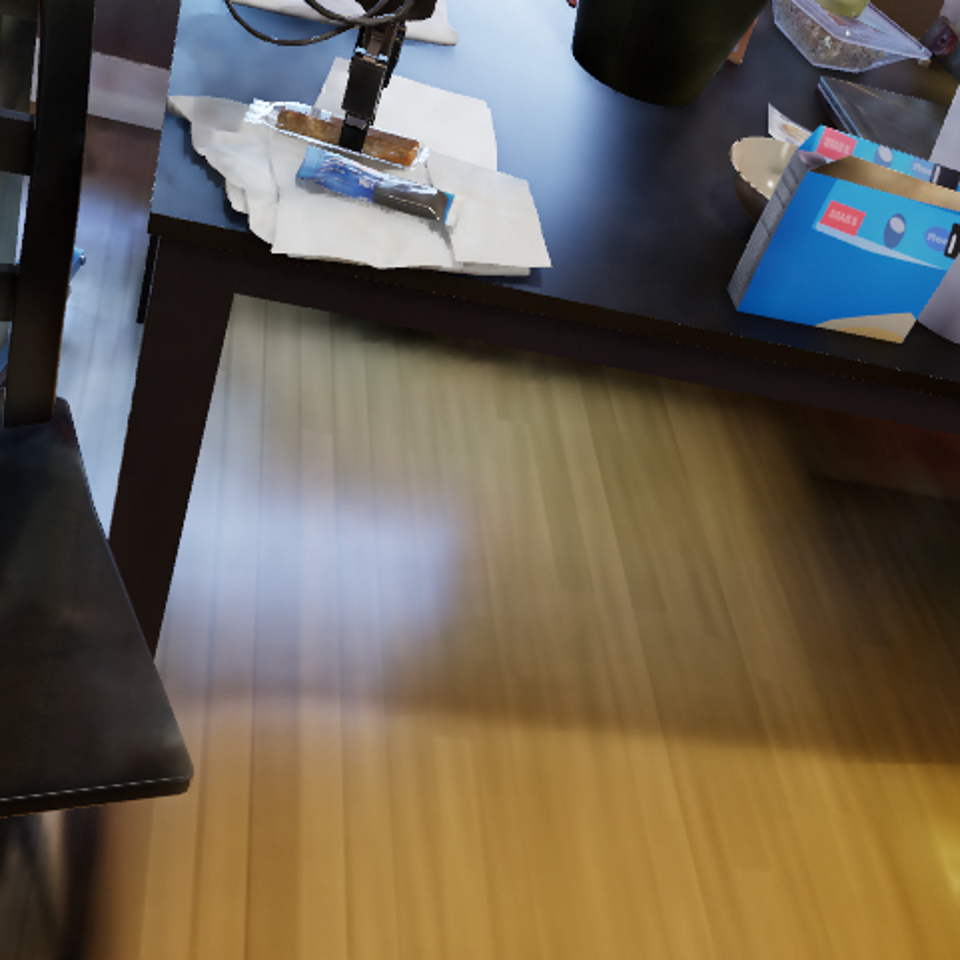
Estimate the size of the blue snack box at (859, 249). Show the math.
True span: about 17.5 cm
Edge pixels: (833, 329), (893, 149)
Span in the image = sqrt((893 - 833)^2 + (329 - 149)^2) = 190 px
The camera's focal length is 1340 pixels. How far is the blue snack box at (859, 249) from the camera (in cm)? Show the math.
Distance = focal length * true span / span in the image = 1340 * 17.5 / 190 = 123.4 cm
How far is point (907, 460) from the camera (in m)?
2.63
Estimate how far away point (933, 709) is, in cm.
211.3
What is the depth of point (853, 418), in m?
2.68
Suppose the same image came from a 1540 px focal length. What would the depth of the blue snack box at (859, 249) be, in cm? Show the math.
Distance = focal length * true span / span in the image = 1540 * 17.5 / 190 = 141.8 cm
